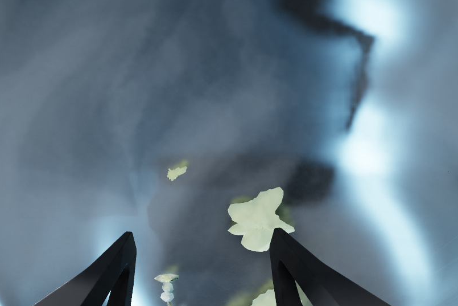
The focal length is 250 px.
For the spot at (191, 185), what's the left/right correction for the gripper (cm)?
Answer: left 0.5
For the spot at (221, 96), what's the left/right correction for the gripper (cm)?
Answer: right 0.6
For the spot at (261, 72), what's the left/right correction for the gripper (cm)?
Answer: right 2.0
How far does the arm still need to advance before the fingertips are even with the spot at (221, 96) (cm)?
Answer: 1.3
